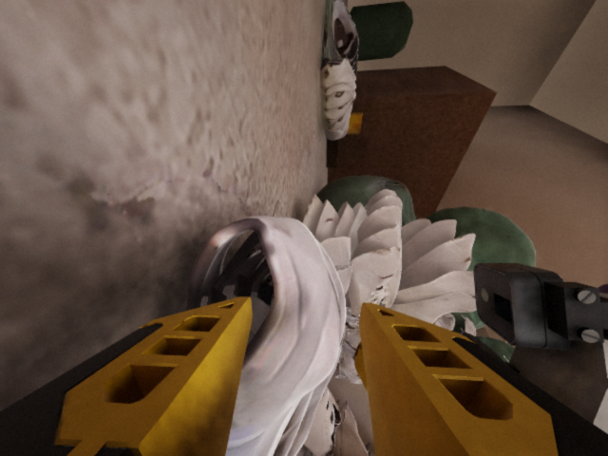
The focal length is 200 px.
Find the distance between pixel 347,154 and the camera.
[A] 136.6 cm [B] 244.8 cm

A

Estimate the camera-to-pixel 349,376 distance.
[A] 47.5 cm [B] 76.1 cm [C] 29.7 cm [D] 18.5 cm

B

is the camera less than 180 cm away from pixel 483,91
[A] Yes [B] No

A

